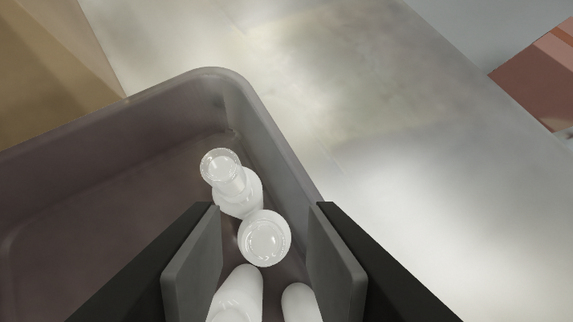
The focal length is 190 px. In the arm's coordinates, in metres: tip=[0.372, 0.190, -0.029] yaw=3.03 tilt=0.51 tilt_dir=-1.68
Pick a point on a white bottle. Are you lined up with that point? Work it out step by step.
White bottle: at (228, 312)
Where the gripper would land: (264, 235)
Error right in the picture ≈ -0.021 m
Error up in the picture ≈ -0.044 m
Picture right, in the arm's axes = (cos(yaw), sin(yaw)) = (cos(3.03), sin(3.03)) = (-0.994, 0.111)
Picture up, in the arm's axes = (-sin(yaw), cos(yaw)) = (-0.111, -0.994)
Move = error right × picture right + error up × picture up = -0.021 × (-0.994, 0.111) + (-0.044) × (-0.111, -0.994) = (0.026, 0.041) m
Goal = tip + move = (0.372, 0.190) + (0.026, 0.041) = (0.398, 0.231) m
Length of the move = √(0.026² + 0.041²) = 0.049 m
Lined up (within 0.02 m)? 0.049 ≥ 0.02, so no
